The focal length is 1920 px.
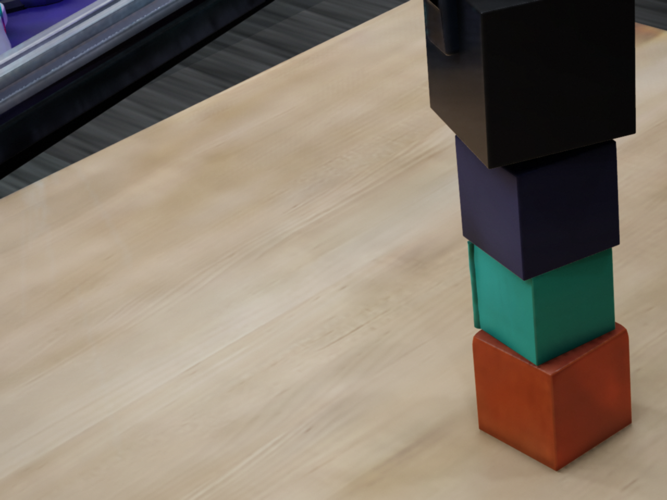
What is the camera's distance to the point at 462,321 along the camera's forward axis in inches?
38.10

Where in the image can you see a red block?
[586, 391]

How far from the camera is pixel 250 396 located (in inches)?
36.56

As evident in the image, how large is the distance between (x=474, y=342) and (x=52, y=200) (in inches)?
14.22

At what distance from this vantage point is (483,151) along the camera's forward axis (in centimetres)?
77.4

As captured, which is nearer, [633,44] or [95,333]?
[633,44]

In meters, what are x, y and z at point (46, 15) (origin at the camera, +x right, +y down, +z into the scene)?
(-0.205, -0.167, 1.371)

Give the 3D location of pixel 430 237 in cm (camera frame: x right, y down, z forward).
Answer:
(5.3, -0.7, 104.5)

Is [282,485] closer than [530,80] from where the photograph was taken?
No

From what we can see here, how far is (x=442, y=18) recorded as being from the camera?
2.518ft

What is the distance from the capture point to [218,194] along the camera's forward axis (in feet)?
3.660

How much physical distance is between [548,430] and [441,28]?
0.189 m

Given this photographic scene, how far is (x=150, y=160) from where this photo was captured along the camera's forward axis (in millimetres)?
1163

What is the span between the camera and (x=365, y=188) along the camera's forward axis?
43.41 inches

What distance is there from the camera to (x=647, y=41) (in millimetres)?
1237

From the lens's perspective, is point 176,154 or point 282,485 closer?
point 282,485

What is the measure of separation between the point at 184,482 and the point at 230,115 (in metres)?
0.383

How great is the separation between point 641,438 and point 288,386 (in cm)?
17.5
